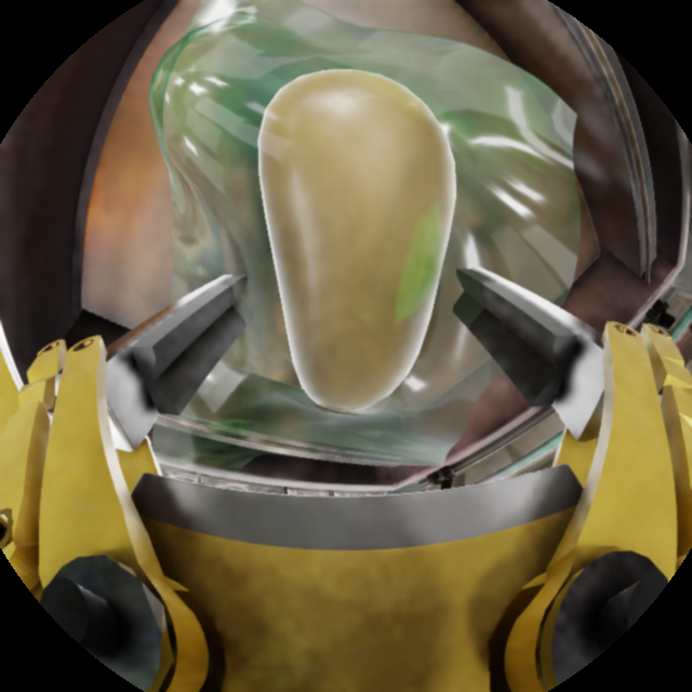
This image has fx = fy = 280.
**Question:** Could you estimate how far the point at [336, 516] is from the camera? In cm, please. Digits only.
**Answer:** 1.9

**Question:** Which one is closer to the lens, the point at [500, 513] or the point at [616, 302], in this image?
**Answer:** point at [500, 513]

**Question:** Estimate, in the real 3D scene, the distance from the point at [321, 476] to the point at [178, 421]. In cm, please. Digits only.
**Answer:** 16.0

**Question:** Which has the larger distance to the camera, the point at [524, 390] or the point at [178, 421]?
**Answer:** point at [178, 421]

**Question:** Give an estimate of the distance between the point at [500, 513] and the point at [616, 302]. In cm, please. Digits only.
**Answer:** 28.6

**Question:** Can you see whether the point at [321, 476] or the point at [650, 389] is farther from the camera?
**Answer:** point at [321, 476]

